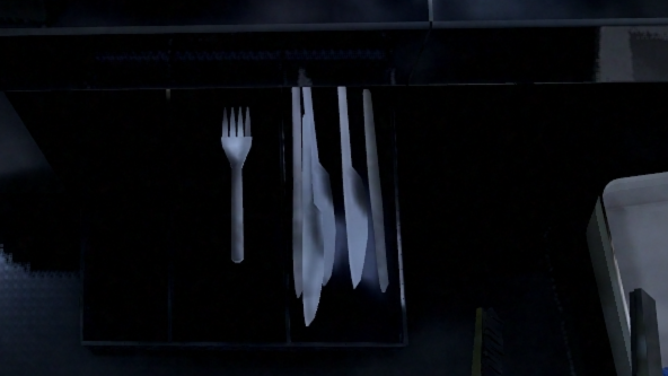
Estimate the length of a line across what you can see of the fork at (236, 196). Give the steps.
Actual size ≈ 10.5 cm
Endpoints: (236, 136), (236, 261)
Size in the image = 261 − 136 = 125 px
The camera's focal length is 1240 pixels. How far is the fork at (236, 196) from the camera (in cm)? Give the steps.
Depth = focal length × actual size / size in the image = 1240 × 10.5 / 125 = 104.2 cm
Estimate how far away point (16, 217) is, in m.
1.038
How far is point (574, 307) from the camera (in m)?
0.984
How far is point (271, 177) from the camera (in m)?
1.025
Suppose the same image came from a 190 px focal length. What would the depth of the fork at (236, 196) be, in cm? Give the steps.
Depth = focal length × actual size / size in the image = 190 × 10.5 / 125 = 16.0 cm
